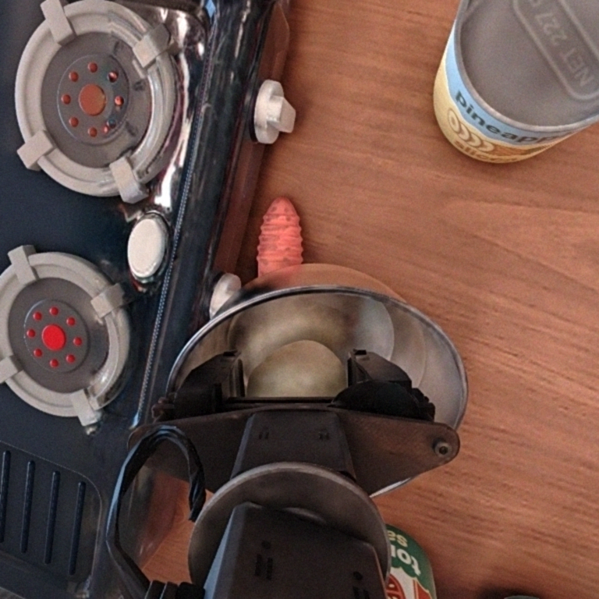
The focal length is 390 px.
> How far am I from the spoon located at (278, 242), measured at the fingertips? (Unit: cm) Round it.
7 centimetres
